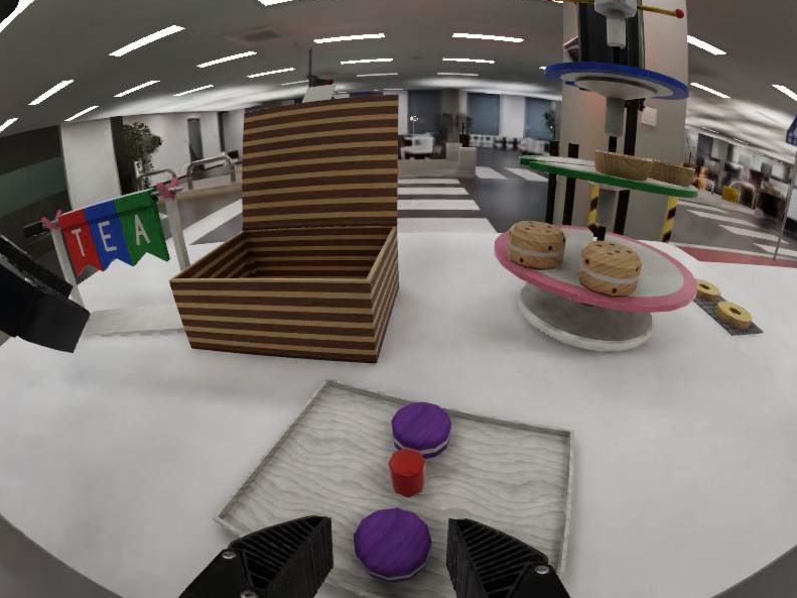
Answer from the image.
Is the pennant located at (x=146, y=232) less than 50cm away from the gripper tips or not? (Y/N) Y
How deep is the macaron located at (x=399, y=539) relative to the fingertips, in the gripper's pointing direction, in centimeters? about 0.6cm
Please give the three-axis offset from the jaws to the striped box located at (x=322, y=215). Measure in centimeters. left 9.7cm, up 24.3cm, forward 22.6cm
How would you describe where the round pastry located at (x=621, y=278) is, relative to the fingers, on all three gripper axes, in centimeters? right 16.7cm, up 13.9cm, forward 8.8cm
